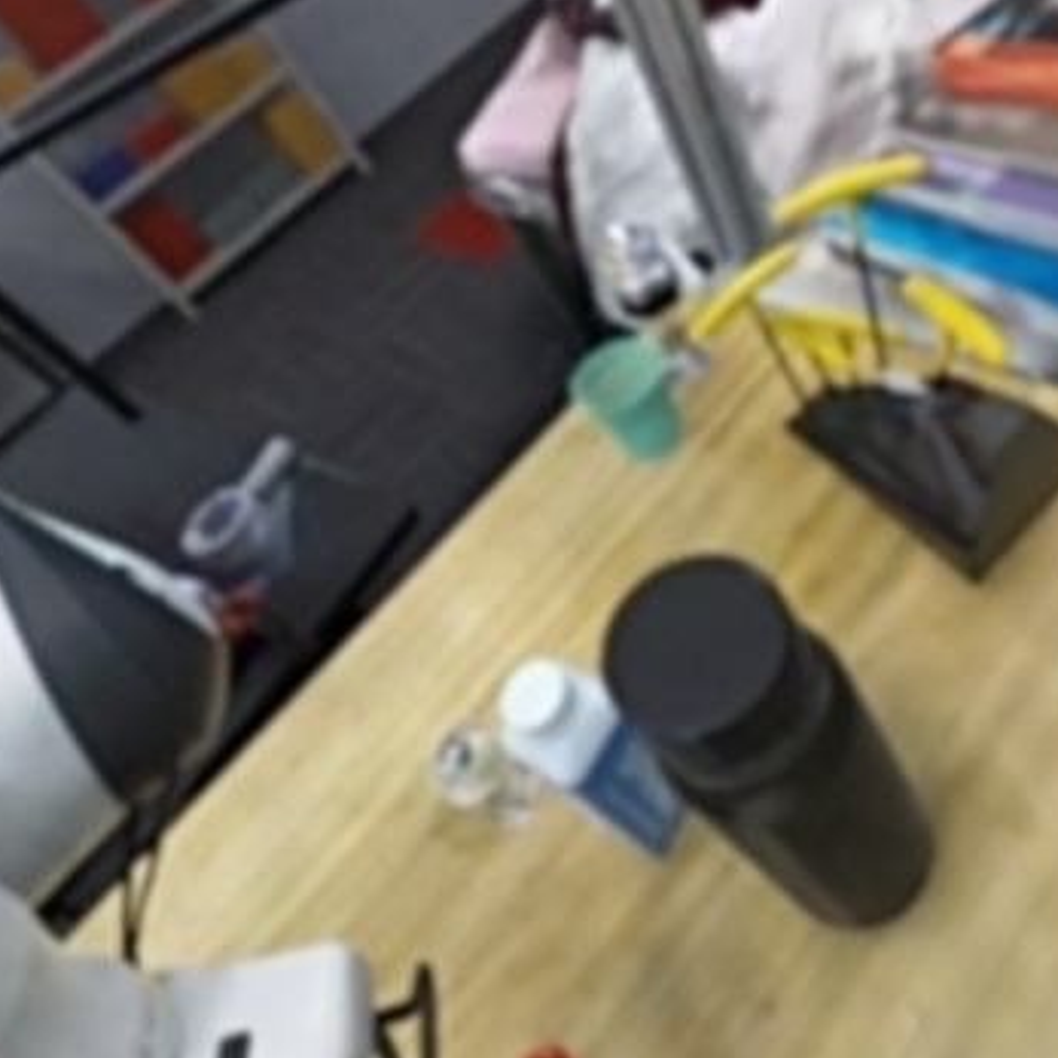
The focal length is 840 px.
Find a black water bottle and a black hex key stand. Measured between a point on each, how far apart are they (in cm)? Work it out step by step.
Black water bottle: pixel (873, 833), depth ~ 34.7 cm
Black hex key stand: pixel (961, 495), depth ~ 48.8 cm
Gap across the image ~ 16.1 cm
Depth gap = 48.8 - 34.7 = 14.1 cm
Distance = sqrt(gap across the image**2 + depth gap**2) = sqrt(16.1**2 + 14.1**2) = 21.4 cm
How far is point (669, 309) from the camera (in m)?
0.69
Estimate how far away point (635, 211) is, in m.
0.94
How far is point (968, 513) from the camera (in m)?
0.49
